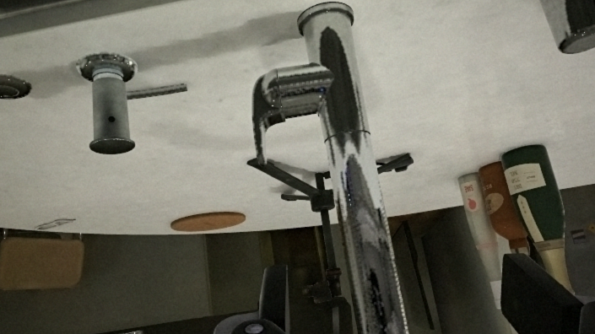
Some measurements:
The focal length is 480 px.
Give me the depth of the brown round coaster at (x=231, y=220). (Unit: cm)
Roughly 119.3 cm.
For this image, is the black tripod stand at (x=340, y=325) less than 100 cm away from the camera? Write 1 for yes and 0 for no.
1
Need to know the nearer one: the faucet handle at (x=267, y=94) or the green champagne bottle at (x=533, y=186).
The faucet handle.
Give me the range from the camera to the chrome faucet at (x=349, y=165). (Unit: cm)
Roughly 37.2 cm.
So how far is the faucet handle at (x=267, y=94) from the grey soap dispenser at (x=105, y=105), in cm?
Roughly 14.5 cm.
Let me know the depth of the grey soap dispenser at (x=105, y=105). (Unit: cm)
Roughly 42.2 cm.
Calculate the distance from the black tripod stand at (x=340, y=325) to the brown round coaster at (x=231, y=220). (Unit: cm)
Roughly 46.2 cm.
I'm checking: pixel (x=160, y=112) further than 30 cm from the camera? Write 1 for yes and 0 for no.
1
